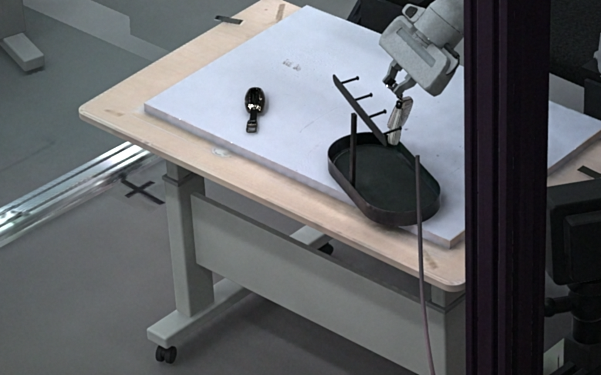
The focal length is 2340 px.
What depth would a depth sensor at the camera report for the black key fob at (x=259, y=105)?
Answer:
4.71 metres.
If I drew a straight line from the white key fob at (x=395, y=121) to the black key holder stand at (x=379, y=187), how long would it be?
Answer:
0.13 metres.
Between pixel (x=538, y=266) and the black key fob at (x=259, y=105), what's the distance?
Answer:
1.55 metres.
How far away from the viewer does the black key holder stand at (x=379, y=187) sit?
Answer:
4.47 metres.
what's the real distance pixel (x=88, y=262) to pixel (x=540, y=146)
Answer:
2.43 metres.
